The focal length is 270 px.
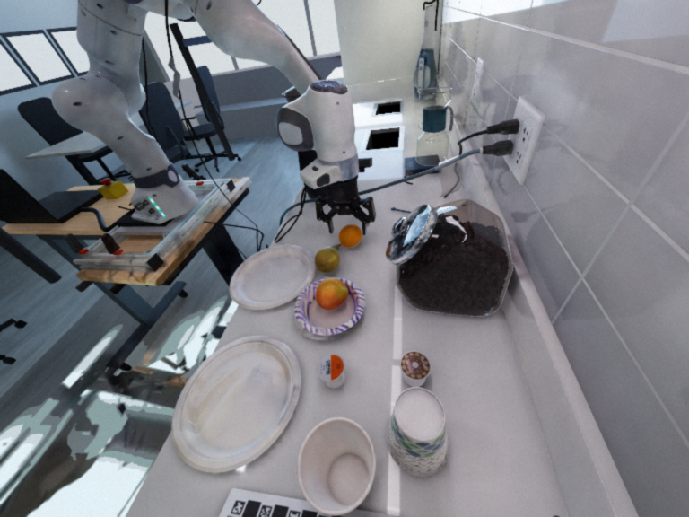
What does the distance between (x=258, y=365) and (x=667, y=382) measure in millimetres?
538

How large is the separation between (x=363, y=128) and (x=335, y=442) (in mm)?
1439

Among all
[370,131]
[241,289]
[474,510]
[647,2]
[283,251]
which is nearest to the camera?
[647,2]

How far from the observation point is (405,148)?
1.176 m

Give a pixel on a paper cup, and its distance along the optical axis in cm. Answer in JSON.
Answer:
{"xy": [341, 441], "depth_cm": 36.8}

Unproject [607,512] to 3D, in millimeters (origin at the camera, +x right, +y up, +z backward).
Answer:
(254, -246, -260)

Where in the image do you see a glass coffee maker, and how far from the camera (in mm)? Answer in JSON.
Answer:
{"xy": [436, 138], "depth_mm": 900}

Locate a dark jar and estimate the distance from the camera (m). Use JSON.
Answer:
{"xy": [450, 279], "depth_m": 0.481}

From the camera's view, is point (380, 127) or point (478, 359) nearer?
point (478, 359)

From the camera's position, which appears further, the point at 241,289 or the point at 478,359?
the point at 241,289

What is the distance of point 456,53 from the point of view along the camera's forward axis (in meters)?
1.094

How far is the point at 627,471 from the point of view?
0.261 meters

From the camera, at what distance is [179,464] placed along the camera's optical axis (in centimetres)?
42.2

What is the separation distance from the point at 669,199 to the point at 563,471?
330 mm

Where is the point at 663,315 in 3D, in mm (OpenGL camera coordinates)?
(265, -47, -224)

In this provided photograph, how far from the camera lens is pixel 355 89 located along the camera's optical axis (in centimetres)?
181.8

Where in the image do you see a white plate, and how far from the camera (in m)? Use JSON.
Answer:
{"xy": [255, 389], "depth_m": 0.491}

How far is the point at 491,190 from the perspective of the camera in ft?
2.167

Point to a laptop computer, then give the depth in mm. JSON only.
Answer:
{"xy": [58, 207], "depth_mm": 1178}

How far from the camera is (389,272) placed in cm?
65.4

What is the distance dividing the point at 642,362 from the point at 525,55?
1.679 ft

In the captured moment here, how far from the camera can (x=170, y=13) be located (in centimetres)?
56.2
